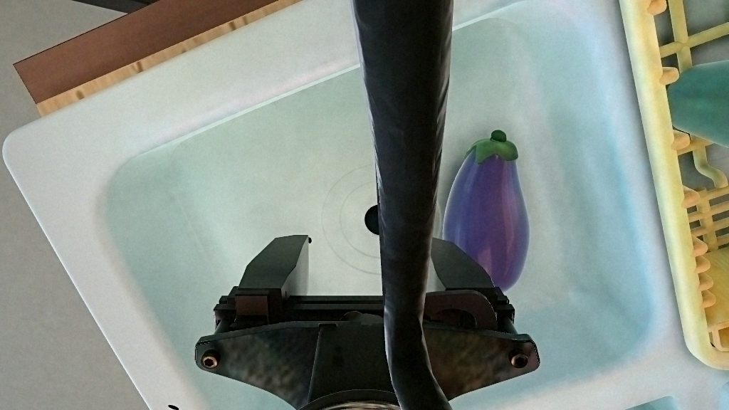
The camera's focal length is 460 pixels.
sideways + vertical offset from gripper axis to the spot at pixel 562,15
In the gripper's own frame, pointing the fingers straight at the spot at pixel 562,15 calls for a shift of 7.5 cm right and 10.0 cm up.
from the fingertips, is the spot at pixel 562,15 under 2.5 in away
no
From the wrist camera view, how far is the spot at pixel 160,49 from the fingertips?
Right now, the spot at pixel 160,49 is 17.1 cm from the gripper tips.
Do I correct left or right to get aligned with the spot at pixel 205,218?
Compared with the jaws, the spot at pixel 205,218 is off to the left.
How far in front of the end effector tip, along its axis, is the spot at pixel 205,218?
The remaining forward travel before the fingers are even with the spot at pixel 205,218 is 5.2 cm.
